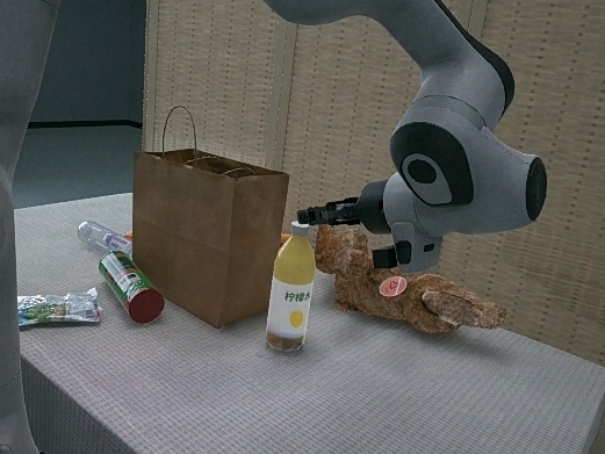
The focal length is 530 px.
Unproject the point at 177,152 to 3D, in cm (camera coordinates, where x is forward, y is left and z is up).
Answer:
(113.2, 27.1, 16.0)

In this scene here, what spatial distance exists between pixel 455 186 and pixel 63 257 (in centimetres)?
96.5

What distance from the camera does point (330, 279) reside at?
1292 millimetres

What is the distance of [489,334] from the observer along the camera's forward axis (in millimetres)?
1124

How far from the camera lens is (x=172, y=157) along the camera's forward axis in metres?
1.120

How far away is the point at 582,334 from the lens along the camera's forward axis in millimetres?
1219

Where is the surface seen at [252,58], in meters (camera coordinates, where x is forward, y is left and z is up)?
(1.477, 0.141, 0.468)

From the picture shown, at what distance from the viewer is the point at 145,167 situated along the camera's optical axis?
1050 millimetres

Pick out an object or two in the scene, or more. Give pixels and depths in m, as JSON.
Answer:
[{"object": "brown plush toy", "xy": [357, 278], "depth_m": 1.022}, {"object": "snack packet", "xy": [78, 310], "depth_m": 0.943}, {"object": "brown paper bag", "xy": [214, 214], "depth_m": 0.953}]

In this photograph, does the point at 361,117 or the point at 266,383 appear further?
the point at 361,117

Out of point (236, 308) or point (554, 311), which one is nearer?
point (236, 308)

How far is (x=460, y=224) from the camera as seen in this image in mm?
617

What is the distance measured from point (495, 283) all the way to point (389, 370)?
0.482 meters

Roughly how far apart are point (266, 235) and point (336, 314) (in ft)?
0.791

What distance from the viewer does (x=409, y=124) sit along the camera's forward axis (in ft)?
1.842

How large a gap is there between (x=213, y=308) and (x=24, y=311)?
33.2cm

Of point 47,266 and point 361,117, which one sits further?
point 361,117

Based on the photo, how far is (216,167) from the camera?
1.133 m
